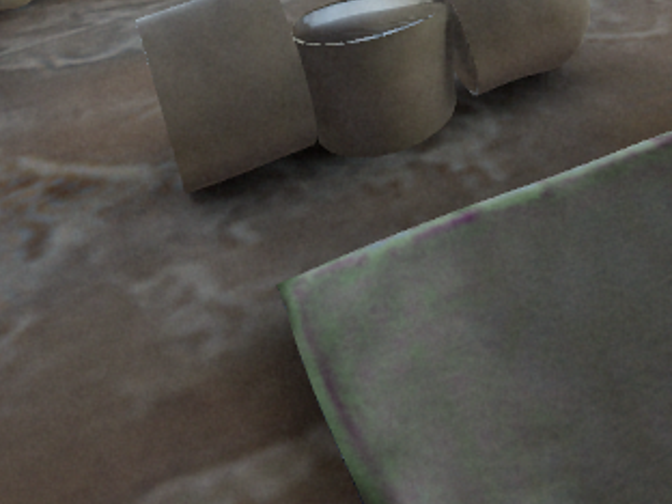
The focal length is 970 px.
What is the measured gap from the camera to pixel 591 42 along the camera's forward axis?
20.9cm

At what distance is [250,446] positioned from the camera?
13.6 cm

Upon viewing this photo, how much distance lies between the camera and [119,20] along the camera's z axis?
26.5 centimetres

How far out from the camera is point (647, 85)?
0.625 feet

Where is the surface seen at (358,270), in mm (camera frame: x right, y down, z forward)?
(4, 3, 150)

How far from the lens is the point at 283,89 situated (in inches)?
6.98

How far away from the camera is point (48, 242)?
0.608ft

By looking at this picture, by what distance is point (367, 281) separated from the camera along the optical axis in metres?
0.15

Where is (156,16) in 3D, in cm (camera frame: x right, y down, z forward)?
(-3.3, -4.4, 18.4)

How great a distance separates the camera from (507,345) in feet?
0.43

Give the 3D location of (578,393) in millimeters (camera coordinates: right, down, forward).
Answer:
(31, 18, 124)

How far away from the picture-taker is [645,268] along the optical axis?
0.450 feet
